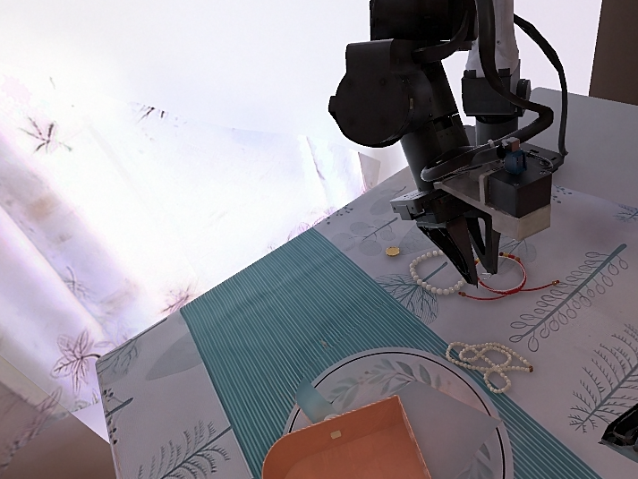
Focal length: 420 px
Could you estimate how far the cream bead necklace seen at (514, 368) is from the camera, in cm?

41.7

How far into the scene is the white pearl bracelet seen at (412, 269), counting from the camera, in cm?

54.9

how far the white pearl bracelet seen at (412, 269) from the red cord bracelet seen at (503, 259)
Give it in cm.

11.4

Estimate the camera's range to the red cord bracelet seen at (503, 259). Give it in cm.

52.3

When you look at this picture and think about how far things are from the camera, which would you say is nearer, pixel (351, 444) or pixel (483, 133)?

pixel (351, 444)

Pixel (434, 99) — depth, in cm?

34.7

Say whether pixel (527, 199) sits closer to the lens than pixel (405, 218) does. Answer yes or no.

Yes.

Along the viewing direction, how far away is pixel (371, 38), in cm?

36.3

